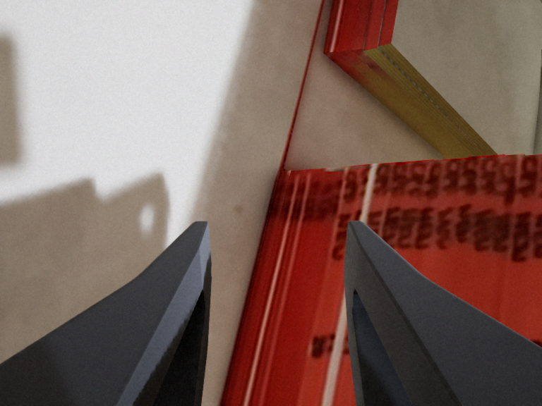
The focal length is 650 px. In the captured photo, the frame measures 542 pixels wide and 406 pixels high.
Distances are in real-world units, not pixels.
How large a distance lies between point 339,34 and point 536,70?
0.23m

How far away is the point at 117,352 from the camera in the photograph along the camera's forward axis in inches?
2.97

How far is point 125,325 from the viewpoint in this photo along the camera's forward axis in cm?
8.3

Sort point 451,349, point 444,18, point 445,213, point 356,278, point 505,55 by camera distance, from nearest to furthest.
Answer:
1. point 451,349
2. point 356,278
3. point 445,213
4. point 444,18
5. point 505,55

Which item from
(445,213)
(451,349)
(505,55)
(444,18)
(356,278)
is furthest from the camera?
(505,55)

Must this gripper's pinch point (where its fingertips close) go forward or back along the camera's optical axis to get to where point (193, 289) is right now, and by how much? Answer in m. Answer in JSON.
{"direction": "back", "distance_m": 0.026}

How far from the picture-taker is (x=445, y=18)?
14.83 inches

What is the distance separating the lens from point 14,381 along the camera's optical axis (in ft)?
0.23

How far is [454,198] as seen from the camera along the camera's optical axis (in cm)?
25.7

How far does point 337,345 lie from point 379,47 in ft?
0.52

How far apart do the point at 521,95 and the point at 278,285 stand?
28.2cm

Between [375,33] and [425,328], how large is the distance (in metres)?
0.28

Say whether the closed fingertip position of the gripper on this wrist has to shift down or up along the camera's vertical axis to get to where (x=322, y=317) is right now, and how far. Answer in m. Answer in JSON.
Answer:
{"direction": "down", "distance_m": 0.039}

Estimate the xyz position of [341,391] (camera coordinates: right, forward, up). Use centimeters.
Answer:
(2.7, 25.1, -7.3)

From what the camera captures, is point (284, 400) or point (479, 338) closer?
point (479, 338)

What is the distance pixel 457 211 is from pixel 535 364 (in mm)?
187

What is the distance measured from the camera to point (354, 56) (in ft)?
1.14

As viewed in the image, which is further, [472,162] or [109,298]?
[472,162]

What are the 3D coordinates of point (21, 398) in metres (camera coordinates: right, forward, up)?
(-0.025, 0.066, -0.020)

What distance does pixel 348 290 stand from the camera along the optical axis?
13.2cm

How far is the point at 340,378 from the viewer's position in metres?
0.25

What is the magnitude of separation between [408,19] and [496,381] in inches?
11.80

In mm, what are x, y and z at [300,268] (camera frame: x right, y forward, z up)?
(13, 286, -29)

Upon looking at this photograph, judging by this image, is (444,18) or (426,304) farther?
(444,18)

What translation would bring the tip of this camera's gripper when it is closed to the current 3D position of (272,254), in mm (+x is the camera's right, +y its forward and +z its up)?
(-1, 162, -15)

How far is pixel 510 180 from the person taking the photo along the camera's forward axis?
24.6 cm

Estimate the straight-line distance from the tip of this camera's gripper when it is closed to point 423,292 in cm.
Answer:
4.7
